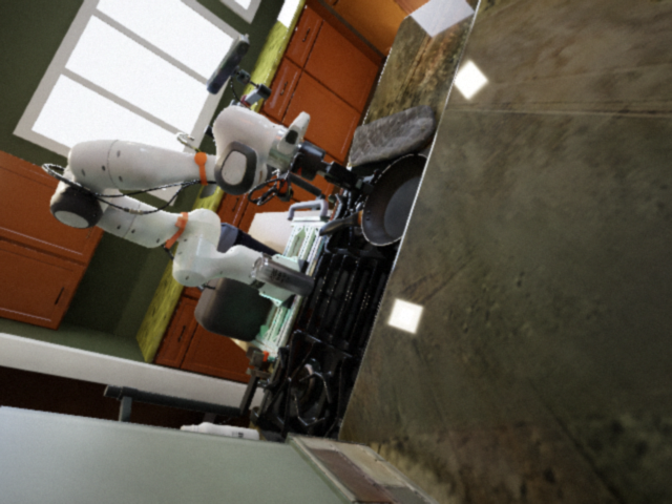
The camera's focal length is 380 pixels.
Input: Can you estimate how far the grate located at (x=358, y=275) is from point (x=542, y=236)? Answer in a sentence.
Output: As the crow flies, point (x=542, y=236) to the grate located at (x=358, y=275) is 0.486m.
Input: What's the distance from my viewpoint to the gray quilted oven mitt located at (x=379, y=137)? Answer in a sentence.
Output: The picture puts the gray quilted oven mitt located at (x=379, y=137) at a depth of 1.061m.
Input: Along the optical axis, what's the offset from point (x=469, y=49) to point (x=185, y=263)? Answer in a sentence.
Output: Taking point (x=469, y=49) as the reference, point (x=185, y=263) is farther away by 0.433m.
